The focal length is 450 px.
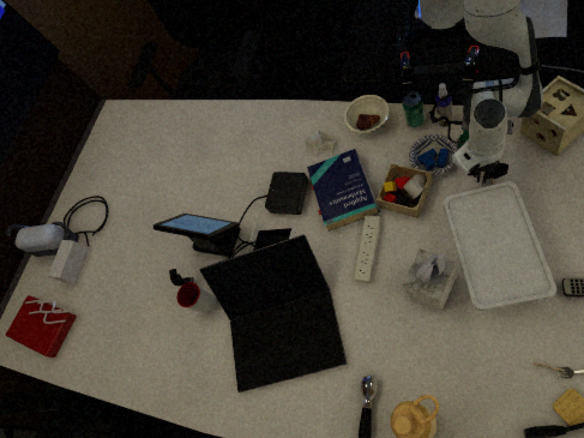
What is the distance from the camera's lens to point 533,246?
1.122m

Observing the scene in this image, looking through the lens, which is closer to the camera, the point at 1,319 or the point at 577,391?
the point at 577,391

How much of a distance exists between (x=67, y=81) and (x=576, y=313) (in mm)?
2111

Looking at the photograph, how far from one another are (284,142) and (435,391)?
38.71 inches

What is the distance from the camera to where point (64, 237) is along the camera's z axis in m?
1.779

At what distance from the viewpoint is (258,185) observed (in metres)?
1.636

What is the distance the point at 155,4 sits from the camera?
7.140 feet

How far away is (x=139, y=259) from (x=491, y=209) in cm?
121.9

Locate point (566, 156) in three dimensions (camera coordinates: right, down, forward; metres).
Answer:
(0.810, -0.184, 1.290)

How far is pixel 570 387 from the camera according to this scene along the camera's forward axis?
1.068 metres

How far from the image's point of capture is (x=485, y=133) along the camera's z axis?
40.89 inches

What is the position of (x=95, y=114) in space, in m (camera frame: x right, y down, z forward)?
(-0.917, -0.488, 2.124)

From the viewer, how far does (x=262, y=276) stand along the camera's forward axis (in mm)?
1355

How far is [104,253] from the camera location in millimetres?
1756

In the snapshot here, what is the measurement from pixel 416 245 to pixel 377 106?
0.531 metres

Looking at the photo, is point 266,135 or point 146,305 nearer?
point 146,305

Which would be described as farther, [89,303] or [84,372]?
[89,303]

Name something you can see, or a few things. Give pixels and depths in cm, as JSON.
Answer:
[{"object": "black electronic box", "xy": [290, 184], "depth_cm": 152.5}, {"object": "yellow-brown rounded square", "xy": [581, 411], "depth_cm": 103.6}, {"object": "laptop", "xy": [296, 313], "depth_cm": 137.3}]
